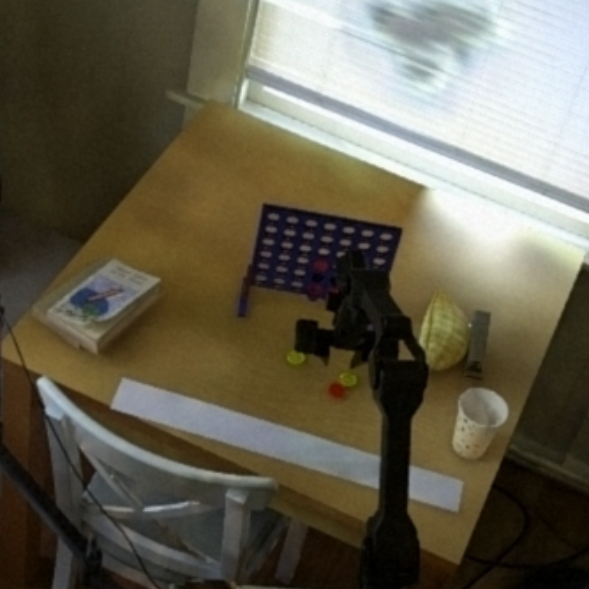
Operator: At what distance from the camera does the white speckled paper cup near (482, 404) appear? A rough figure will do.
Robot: 2.4 m.
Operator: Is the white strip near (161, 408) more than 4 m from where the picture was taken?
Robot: No.
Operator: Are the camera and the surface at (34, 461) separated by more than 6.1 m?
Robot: No.
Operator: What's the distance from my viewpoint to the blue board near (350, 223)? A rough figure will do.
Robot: 2.4 m.
